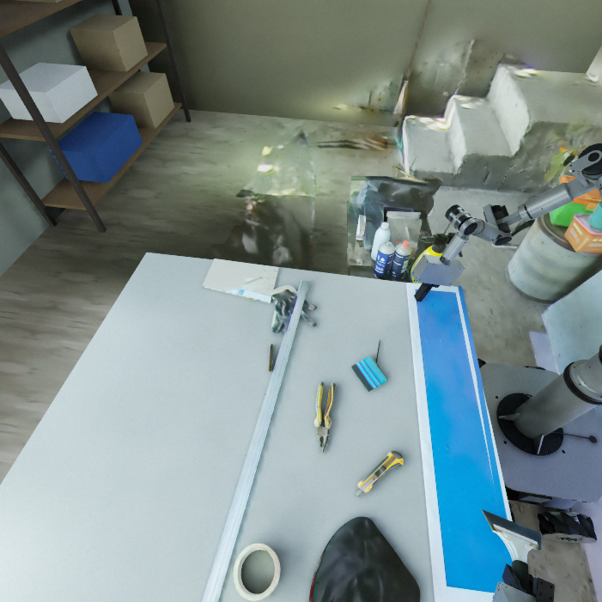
What's the camera's distance to the metal ruler at pixel (x=233, y=529)? Round it. Write numbers in words. -> Eighty-two centimetres.
What's the camera's distance to the utility knife at pixel (x=386, y=462)? Round it. Write numbers in words. -> Ninety centimetres.
What's the camera's distance to the tape roll at pixel (x=243, y=556)? Round it. Write numbers in words. -> Seventy-six centimetres.
